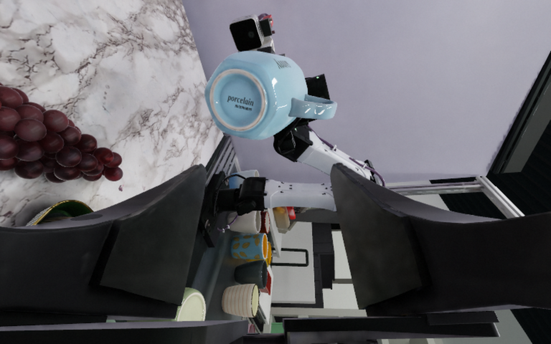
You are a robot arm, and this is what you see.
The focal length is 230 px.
**Looking at the image, how far left or right of the fingertips is the dark red grapes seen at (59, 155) (millimeters)?**
218 mm left, roughly.

**Hey, is the hand aimed at the light blue mug seen at (240, 89) to within about 10 mm? Return a boolean.**
false

**how much do we shift the wrist sideways to center the fingers on the surface at (17, 13)
(in millimeters)**
It's 267 mm left.

**How much more forward travel do the fingers need to be level with the dark red grapes (millimeters)?**
The dark red grapes are 66 mm ahead.

